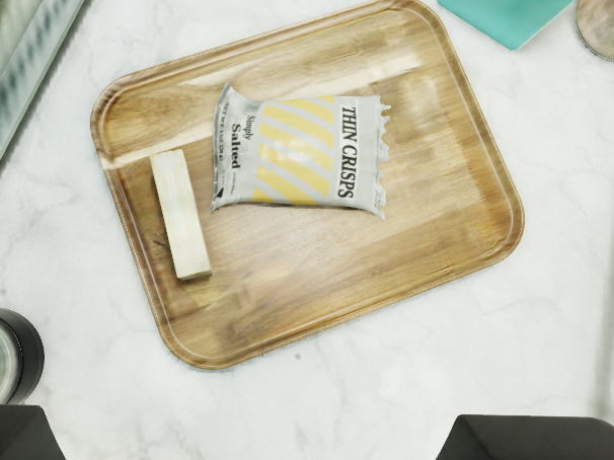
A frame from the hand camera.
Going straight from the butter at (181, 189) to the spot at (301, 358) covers 20 cm.
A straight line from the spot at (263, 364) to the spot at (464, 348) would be 21 cm long.
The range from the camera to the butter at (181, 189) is 35 cm.
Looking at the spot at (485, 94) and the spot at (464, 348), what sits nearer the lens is the spot at (464, 348).
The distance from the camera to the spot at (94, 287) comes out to 36 cm.
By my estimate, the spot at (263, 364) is 38 cm from the camera.
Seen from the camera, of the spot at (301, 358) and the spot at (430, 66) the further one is the spot at (430, 66).
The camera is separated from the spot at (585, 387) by 44 cm.
